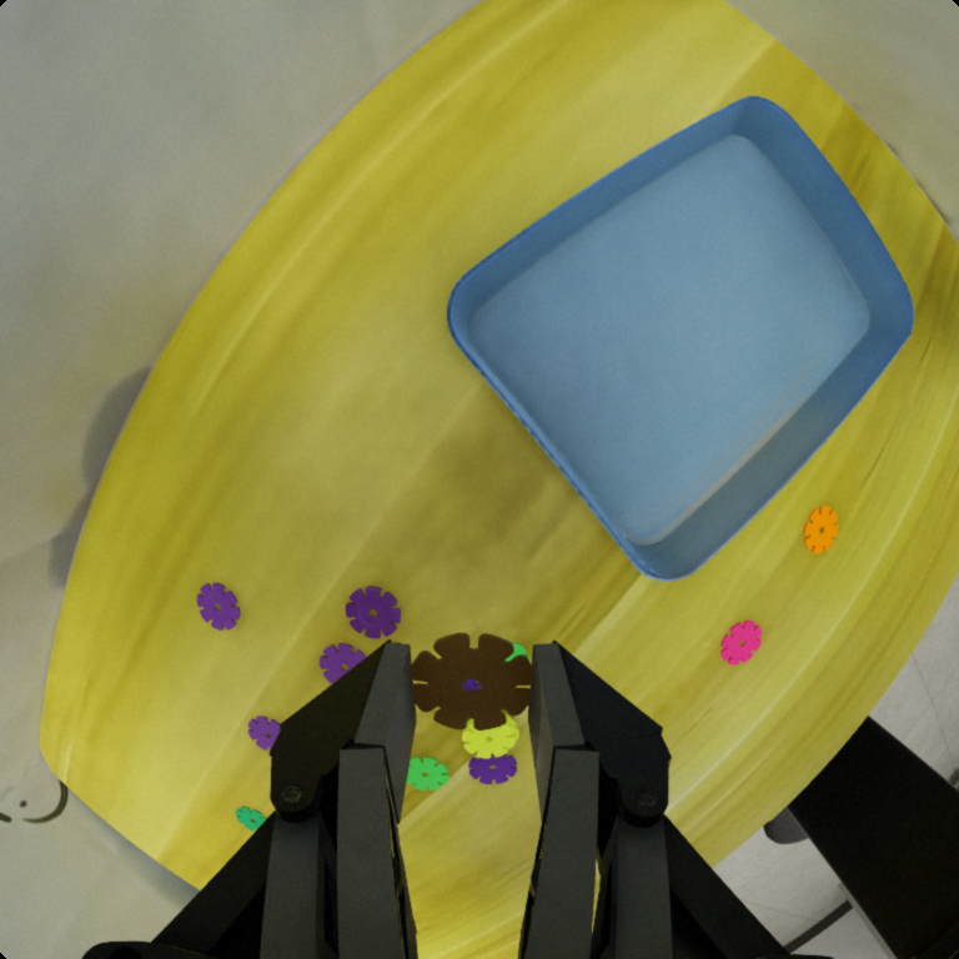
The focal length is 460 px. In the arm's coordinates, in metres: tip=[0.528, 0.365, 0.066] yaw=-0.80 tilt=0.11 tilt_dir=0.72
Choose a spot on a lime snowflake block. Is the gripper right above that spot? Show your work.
Lime snowflake block: pixel (502, 739)
Where the gripper would land: (474, 548)
Gap right in the image ≈ 0.017 m
Gap up in the image ≈ -0.123 m
Image right, in the arm's axes = (cos(yaw), sin(yaw)) = (cos(-0.80), sin(-0.80)) = (0.697, -0.717)
Image up, in the arm's axes = (-sin(yaw), cos(yaw)) = (0.717, 0.697)
Move = gap right × image right + gap up × image up = 0.017 × (0.697, -0.717) + (-0.123) × (0.717, 0.697) = (-0.076, -0.098) m
Goal = tip + move = (0.528, 0.365) + (-0.076, -0.098) = (0.452, 0.267) m
Distance to move = √((-0.076)² + (-0.098)²) = 0.124 m
Lined up (within 0.02 m)? 0.124 ≥ 0.02, so no
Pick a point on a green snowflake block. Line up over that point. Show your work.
Green snowflake block: pixel (432, 777)
Where the gripper would land: (474, 548)
Gap right in the image ≈ -0.028 m
Gap up in the image ≈ -0.165 m
Image right, in the arm's axes = (cos(yaw), sin(yaw)) = (cos(-0.80), sin(-0.80)) = (0.697, -0.717)
Image up, in the arm's axes = (-sin(yaw), cos(yaw)) = (0.717, 0.697)
Move = gap right × image right + gap up × image up = -0.028 × (0.697, -0.717) + (-0.165) × (0.717, 0.697) = (-0.138, -0.095) m
Goal = tip + move = (0.528, 0.365) + (-0.138, -0.095) = (0.390, 0.270) m
Distance to move = √((-0.138)² + (-0.095)²) = 0.168 m
Lined up to begin with (within 0.02 m)? 0.168 ≥ 0.02, so no
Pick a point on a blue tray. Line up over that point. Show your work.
Blue tray: pixel (617, 315)
Where the gripper would land: (474, 548)
Gap right in the image ≈ 0.077 m
Gap up in the image ≈ 0.126 m
Image right, in the arm's axes = (cos(yaw), sin(yaw)) = (cos(-0.80), sin(-0.80)) = (0.697, -0.717)
Image up, in the arm's axes = (-sin(yaw), cos(yaw)) = (0.717, 0.697)
Move = gap right × image right + gap up × image up = 0.077 × (0.697, -0.717) + 0.126 × (0.717, 0.697) = (0.144, 0.033) m
Goal = tip + move = (0.528, 0.365) + (0.144, 0.033) = (0.672, 0.398) m
Distance to move = √(0.144² + 0.033²) = 0.148 m
Lined up to begin with (within 0.02 m)? 0.148 ≥ 0.02, so no
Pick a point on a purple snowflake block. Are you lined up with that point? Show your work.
Purple snowflake block: pixel (214, 596)
Where the gripper would land: (474, 548)
Gap right in the image ≈ -0.164 m
Gap up in the image ≈ -0.036 m
Image right, in the arm's axes = (cos(yaw), sin(yaw)) = (cos(-0.80), sin(-0.80)) = (0.697, -0.717)
Image up, in the arm's axes = (-sin(yaw), cos(yaw)) = (0.717, 0.697)
Move = gap right × image right + gap up × image up = -0.164 × (0.697, -0.717) + (-0.036) × (0.717, 0.697) = (-0.140, 0.092) m
Goal = tip + move = (0.528, 0.365) + (-0.140, 0.092) = (0.388, 0.457) m
Distance to move = √((-0.140)² + 0.092²) = 0.168 m
Lined up (within 0.02 m)? 0.168 ≥ 0.02, so no
